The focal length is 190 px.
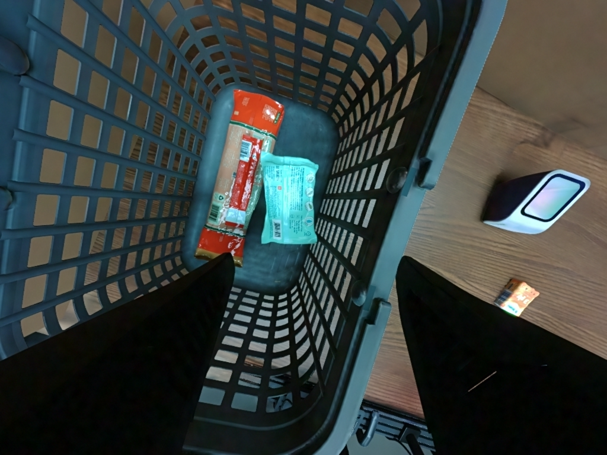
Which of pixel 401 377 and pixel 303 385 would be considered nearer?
pixel 303 385

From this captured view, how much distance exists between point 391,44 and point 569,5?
286 millimetres

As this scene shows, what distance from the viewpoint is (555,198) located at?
0.364 meters

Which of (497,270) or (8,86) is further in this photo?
(497,270)

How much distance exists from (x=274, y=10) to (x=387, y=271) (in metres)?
0.275

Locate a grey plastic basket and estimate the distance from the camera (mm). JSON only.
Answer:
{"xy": [446, 67], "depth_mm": 126}

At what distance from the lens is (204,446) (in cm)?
15.2

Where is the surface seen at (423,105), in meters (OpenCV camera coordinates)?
(0.087, -0.088, 0.137)

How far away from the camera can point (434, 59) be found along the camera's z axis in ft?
0.459

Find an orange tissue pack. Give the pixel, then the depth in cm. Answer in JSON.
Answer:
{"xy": [522, 294], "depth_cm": 43.3}

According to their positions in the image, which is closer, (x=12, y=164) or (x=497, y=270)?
(x=12, y=164)

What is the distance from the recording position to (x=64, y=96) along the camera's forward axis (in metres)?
0.145

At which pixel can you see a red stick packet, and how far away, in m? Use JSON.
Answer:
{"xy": [245, 175], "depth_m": 0.317}

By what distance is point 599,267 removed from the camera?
0.464 meters

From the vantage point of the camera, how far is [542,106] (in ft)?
1.221

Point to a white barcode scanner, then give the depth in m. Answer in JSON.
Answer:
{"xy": [546, 189], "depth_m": 0.372}

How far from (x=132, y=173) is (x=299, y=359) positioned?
1.463 ft

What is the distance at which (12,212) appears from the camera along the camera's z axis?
13.7 centimetres

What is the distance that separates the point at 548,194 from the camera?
371 millimetres

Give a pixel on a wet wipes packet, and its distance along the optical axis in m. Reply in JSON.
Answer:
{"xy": [293, 182], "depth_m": 0.258}

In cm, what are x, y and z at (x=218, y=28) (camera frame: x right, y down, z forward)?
(-10.3, -24.2, 23.0)

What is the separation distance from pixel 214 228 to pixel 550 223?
642mm
